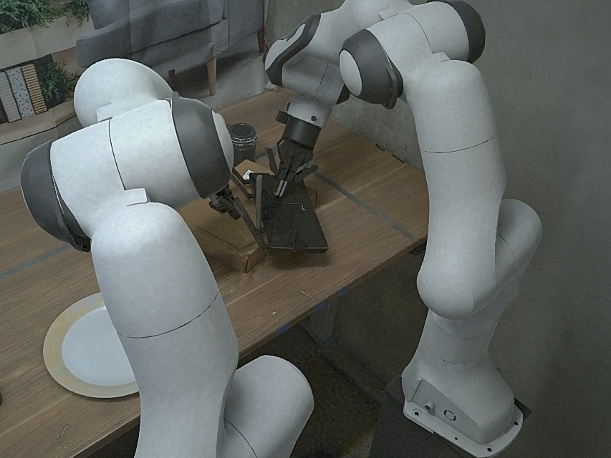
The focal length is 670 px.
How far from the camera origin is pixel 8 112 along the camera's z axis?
1.488 metres

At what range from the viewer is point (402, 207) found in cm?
165.7

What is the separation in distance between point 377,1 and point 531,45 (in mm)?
541

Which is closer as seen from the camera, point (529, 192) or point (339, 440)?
point (529, 192)

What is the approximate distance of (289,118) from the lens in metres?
1.456

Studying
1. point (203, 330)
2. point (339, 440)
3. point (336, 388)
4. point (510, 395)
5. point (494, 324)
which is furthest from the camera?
point (336, 388)

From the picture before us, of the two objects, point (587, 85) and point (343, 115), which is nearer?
point (587, 85)

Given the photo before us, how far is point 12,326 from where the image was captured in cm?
129.0

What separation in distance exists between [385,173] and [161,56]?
651mm

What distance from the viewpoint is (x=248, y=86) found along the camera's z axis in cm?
200.2

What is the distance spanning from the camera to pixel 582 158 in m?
1.414

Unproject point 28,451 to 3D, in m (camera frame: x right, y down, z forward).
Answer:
(-0.456, 0.365, 1.096)

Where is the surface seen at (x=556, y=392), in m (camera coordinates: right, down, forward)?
(0.633, 0.412, 1.716)

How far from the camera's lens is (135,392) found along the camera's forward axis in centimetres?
117.6

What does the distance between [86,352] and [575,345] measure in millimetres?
1112

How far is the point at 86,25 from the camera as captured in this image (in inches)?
58.23

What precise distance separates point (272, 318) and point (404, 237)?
399 mm
